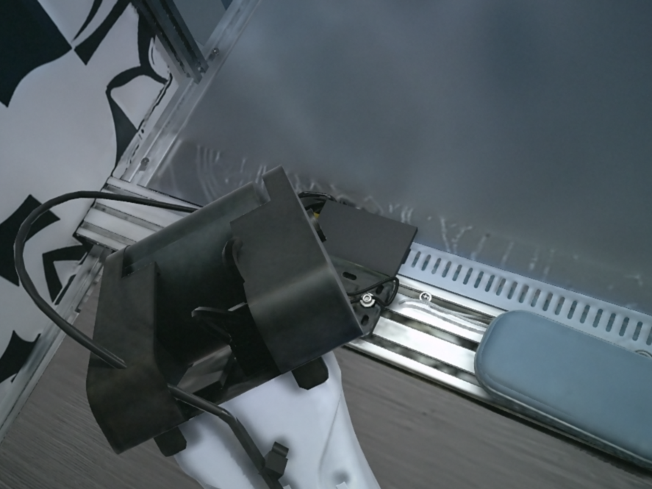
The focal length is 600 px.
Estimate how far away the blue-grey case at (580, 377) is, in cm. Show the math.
Actual span ≈ 8.4 cm
Edge pixels: (558, 427), (599, 337)
Span in pixels = √((599 - 558)² + (427 - 337)²) = 99 px
Depth = focal length × actual span / span in pixels = 600 × 8.4 / 99 = 50.9 cm
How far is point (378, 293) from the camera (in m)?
0.615
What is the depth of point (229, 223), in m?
0.251
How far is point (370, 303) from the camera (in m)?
0.600
